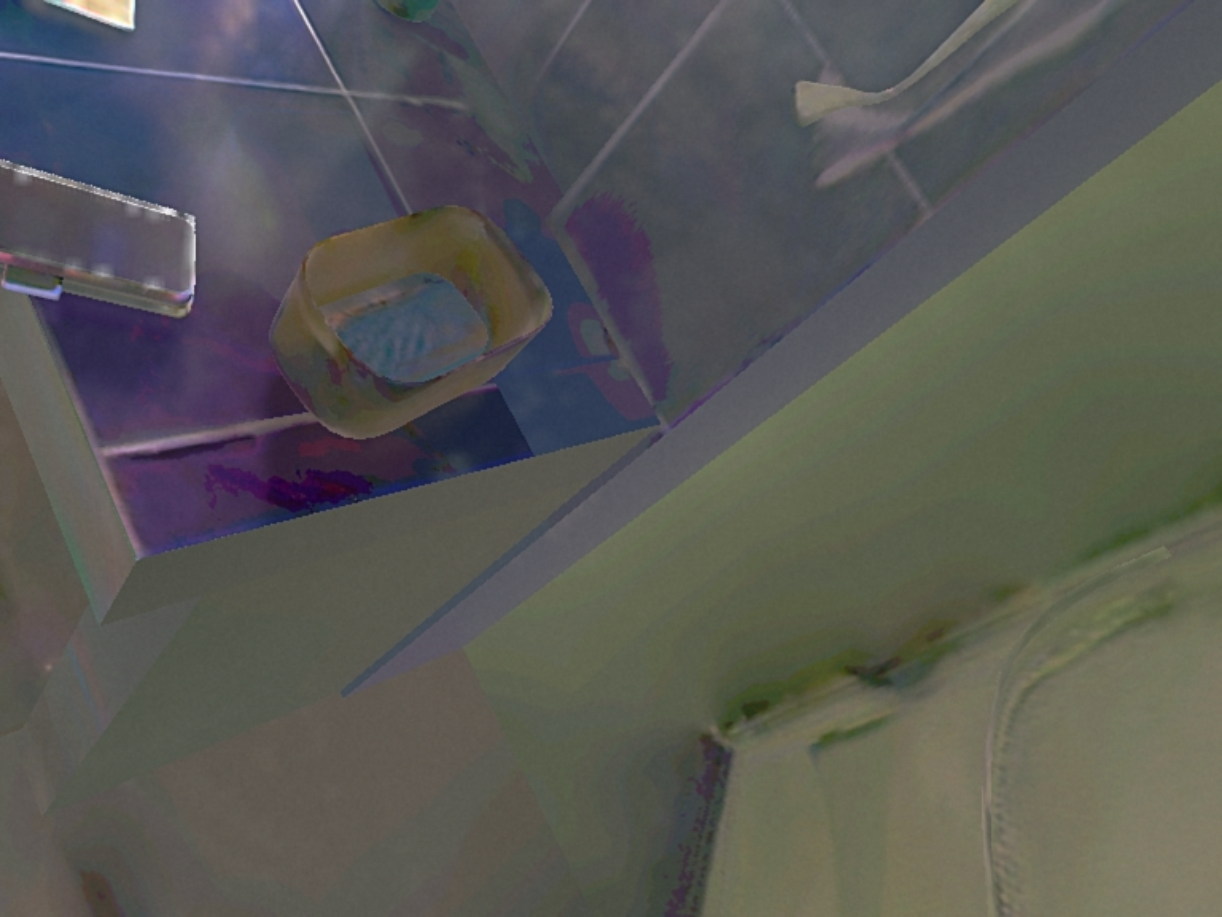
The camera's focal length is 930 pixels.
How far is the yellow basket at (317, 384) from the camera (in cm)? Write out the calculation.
True size ≈ 12.7 cm
Edges: (360, 229), (450, 401)
Size in pixels = √((450 - 360)² + (401 - 229)²) = 194 px
Distance = focal length · true size / size in pixels = 930 · 12.7 / 194 = 60.9 cm
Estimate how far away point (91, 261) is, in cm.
55.1
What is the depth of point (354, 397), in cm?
57.3
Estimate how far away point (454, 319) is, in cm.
68.9
